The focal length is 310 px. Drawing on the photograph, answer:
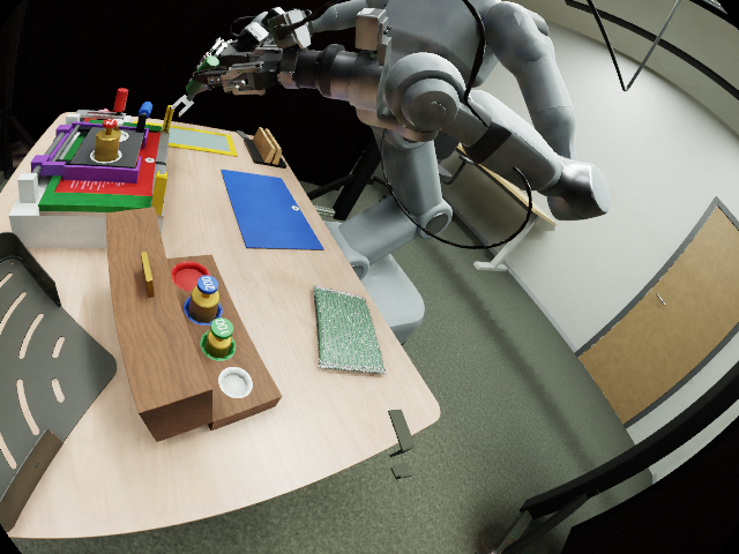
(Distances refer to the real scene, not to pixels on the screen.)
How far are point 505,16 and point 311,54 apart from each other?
0.378 meters

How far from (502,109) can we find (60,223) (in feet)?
1.797

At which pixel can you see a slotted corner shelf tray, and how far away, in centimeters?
(91, 368), 18.8 centimeters

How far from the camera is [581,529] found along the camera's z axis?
71.3 cm

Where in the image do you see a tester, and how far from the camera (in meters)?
(82, 221), 0.234 meters

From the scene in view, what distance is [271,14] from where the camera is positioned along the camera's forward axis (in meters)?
0.399

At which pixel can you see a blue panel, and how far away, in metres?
[262, 211], 0.500 metres

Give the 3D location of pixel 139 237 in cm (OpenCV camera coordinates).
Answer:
(-19.9, -3.4, 21.1)

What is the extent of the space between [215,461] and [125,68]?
1629 mm

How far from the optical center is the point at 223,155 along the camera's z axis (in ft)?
1.913

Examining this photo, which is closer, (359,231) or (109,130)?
(109,130)

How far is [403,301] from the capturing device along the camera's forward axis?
43.32 inches

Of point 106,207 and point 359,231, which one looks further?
point 359,231

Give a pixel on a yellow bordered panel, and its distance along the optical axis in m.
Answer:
(211, 141), 0.597 m

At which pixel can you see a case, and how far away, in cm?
(221,390), 23.3 cm

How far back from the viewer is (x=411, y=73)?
0.870ft

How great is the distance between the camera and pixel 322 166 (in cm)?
178.3

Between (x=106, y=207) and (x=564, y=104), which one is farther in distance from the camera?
(x=564, y=104)

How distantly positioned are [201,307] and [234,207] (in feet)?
0.862

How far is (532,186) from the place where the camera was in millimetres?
385

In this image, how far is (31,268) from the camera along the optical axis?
0.184 m

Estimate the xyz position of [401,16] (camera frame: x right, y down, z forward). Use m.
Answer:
(0.072, -0.589, 0.515)
